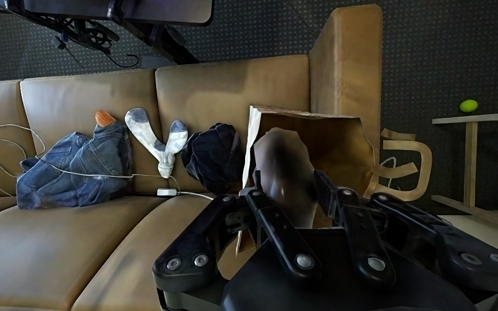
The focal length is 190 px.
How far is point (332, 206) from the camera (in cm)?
13.1
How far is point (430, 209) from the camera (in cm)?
108.1
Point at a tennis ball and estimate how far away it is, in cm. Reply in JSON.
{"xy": [472, 106], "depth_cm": 98.6}
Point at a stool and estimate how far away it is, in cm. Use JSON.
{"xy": [472, 151], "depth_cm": 88.8}
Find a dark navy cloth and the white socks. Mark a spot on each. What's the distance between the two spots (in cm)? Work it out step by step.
Dark navy cloth: at (224, 159), depth ~ 62.8 cm
White socks: at (135, 125), depth ~ 74.0 cm
Gap in the image plane ~ 37.7 cm
Depth gap = 74.0 - 62.8 = 11.2 cm
Total distance = sqrt(gap in the image plane**2 + depth gap**2) = sqrt(37.7**2 + 11.2**2) = 39.3 cm
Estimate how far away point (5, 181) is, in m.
0.865
